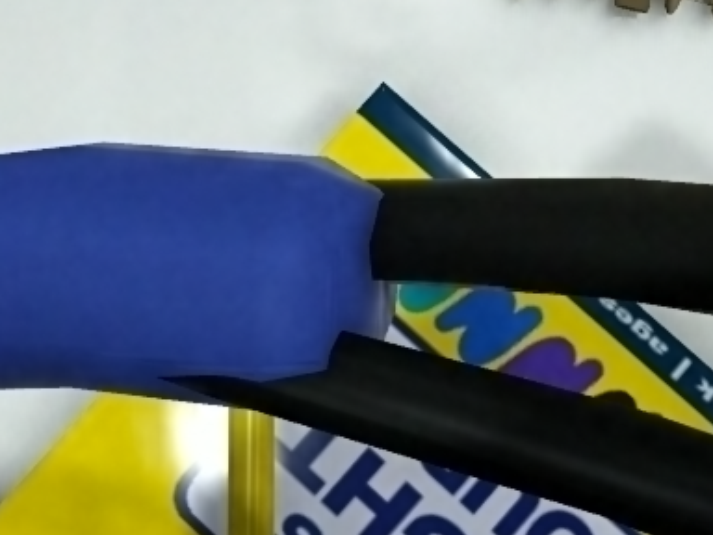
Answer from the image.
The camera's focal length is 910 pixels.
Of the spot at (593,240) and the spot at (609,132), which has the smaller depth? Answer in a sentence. Checking the spot at (593,240) against the spot at (609,132), the one with less depth is the spot at (593,240).
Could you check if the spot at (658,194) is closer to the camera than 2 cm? No.
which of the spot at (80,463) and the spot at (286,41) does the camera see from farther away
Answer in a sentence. As for the spot at (80,463) and the spot at (286,41), the farther away is the spot at (286,41).
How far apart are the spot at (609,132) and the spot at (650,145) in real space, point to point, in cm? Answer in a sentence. The straight-line distance between the spot at (609,132) and the spot at (650,145) is 0.9 cm.
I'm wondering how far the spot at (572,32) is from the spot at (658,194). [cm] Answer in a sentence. The 3D distance between the spot at (658,194) and the spot at (572,32) comes to 16.6 cm.
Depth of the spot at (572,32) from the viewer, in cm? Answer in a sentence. The estimated depth of the spot at (572,32) from the camera is 19.3 cm.
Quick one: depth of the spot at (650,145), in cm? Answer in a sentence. In camera coordinates, the spot at (650,145) has a depth of 19.2 cm.
